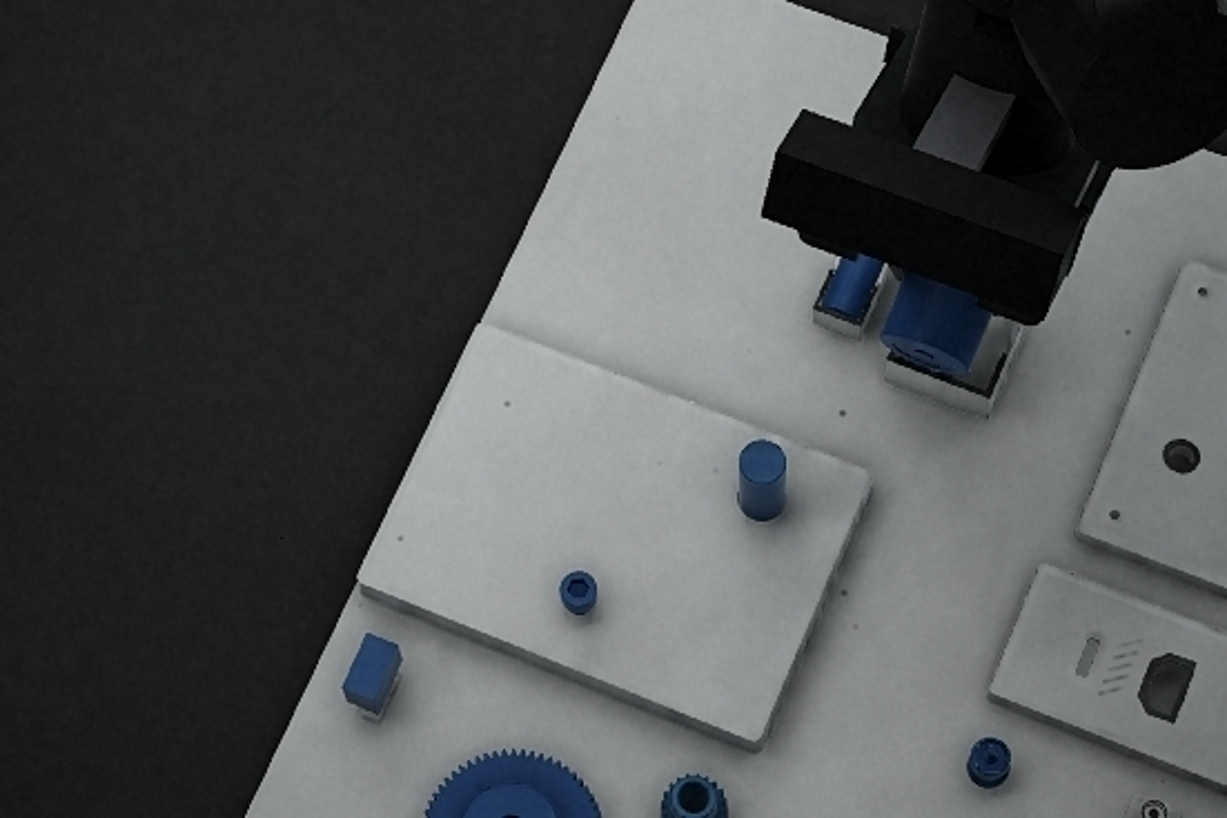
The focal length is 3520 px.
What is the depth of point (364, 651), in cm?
119.5
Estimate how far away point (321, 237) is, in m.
1.295
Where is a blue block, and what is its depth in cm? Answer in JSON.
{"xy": [384, 669], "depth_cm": 119.2}
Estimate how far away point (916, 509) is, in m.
1.231
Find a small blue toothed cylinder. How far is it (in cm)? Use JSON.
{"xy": [671, 799], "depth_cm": 117.4}
